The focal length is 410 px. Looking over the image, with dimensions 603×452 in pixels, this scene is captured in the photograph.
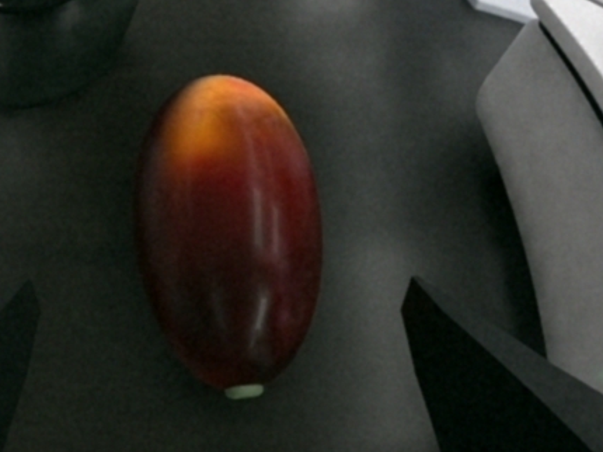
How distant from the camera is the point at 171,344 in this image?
11.5 cm

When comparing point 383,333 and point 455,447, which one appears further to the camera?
point 383,333

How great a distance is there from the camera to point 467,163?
0.222 metres

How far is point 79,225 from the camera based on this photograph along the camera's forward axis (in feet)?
0.533

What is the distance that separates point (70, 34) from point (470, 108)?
0.790ft

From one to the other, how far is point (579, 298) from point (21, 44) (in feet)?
0.918

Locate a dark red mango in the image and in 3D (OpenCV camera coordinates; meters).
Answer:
[219,229], at (-0.022, 0.001, 0.108)

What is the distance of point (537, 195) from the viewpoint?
0.527 feet

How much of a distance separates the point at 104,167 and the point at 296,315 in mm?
125

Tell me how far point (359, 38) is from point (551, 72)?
14.6cm

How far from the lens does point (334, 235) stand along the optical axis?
0.602ft

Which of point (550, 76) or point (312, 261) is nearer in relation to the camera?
point (312, 261)

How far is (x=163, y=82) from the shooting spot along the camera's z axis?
0.695 feet

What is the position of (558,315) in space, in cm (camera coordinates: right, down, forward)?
(10.7, 3.5, 14.3)

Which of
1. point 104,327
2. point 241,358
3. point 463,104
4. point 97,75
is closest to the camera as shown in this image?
point 241,358

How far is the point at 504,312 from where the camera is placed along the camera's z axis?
0.182 meters

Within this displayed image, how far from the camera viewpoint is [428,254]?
0.617 feet

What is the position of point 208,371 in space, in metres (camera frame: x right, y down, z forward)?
(-0.026, 0.042, 0.111)
